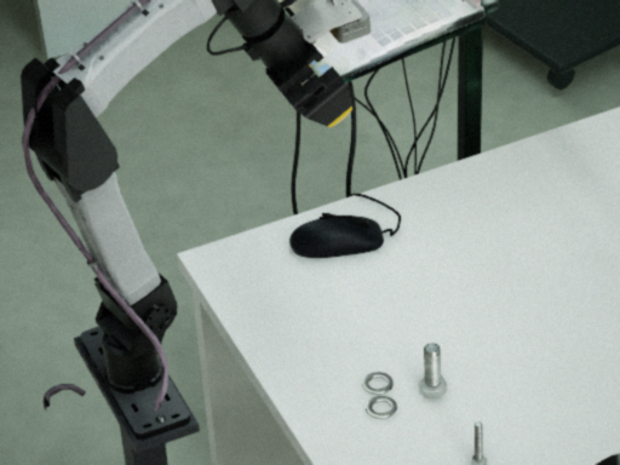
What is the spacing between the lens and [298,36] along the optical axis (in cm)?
267.7

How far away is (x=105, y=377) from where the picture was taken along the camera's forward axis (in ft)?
9.28

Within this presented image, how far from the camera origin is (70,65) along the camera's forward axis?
2528 millimetres

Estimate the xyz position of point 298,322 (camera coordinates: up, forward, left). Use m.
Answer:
(-0.110, 2.916, 0.014)

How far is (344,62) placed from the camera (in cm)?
304.4

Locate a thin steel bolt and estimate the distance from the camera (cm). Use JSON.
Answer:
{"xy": [480, 459], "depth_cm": 270.4}

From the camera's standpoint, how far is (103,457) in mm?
3820

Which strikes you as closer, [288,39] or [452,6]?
[288,39]

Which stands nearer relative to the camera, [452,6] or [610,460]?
[610,460]

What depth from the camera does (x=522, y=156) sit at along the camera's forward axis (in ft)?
10.32

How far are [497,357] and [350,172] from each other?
412mm

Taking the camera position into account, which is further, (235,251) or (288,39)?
(235,251)

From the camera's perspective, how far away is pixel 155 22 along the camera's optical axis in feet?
8.34

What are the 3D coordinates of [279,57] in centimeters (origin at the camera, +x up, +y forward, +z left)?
(19.6, 267.3, 3.5)

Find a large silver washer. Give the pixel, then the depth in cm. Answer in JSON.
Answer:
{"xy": [388, 385], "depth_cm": 281.6}

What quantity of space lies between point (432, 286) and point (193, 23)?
558 mm

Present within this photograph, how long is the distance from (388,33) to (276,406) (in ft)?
1.80

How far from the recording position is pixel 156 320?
275.3 centimetres

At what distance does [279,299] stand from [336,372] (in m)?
0.15
